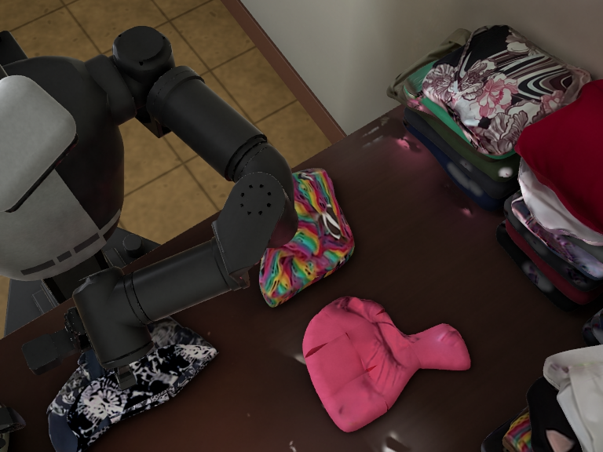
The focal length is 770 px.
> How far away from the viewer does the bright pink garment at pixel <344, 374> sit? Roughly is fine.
1.4 m.
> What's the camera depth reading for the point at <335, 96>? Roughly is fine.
2.5 m.
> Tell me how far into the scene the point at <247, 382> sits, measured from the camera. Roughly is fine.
1.4 m.
